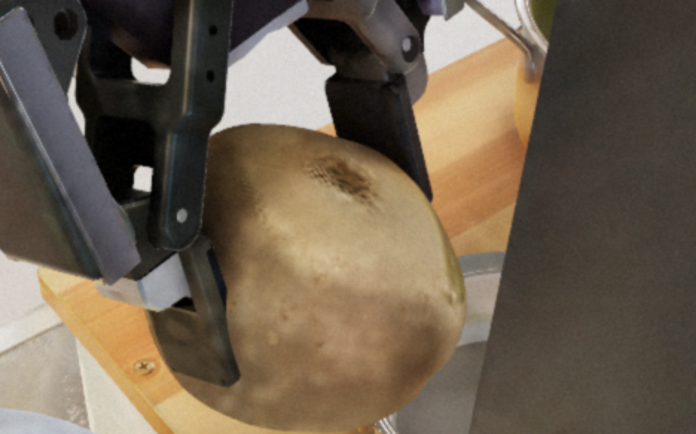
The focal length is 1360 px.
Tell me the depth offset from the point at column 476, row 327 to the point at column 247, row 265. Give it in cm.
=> -16.7 cm
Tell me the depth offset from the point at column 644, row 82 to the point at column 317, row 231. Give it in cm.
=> 10.1 cm
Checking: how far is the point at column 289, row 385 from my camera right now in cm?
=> 29.9 cm
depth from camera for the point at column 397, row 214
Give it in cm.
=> 31.5 cm
